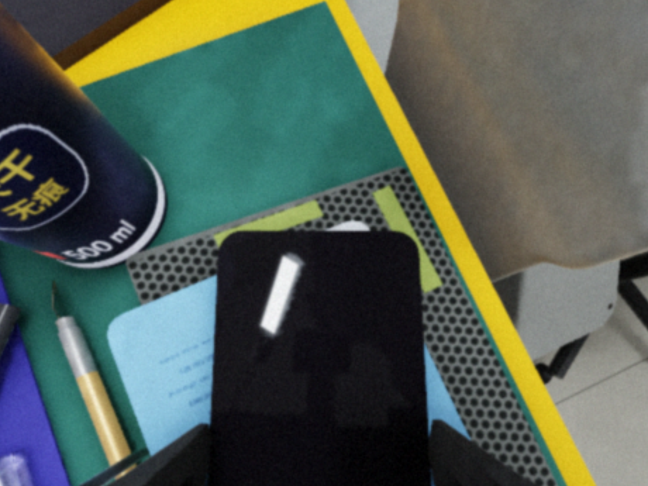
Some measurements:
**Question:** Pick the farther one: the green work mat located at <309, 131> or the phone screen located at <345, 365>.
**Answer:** green work mat

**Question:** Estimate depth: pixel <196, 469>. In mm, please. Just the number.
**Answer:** 83

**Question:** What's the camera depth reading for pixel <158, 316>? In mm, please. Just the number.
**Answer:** 114

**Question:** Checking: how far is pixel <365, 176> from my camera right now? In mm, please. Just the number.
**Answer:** 172

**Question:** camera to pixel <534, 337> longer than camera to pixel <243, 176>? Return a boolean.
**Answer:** true

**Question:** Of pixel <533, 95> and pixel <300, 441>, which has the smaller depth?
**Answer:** pixel <300, 441>

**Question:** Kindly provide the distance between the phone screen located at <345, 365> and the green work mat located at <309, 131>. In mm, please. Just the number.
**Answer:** 126

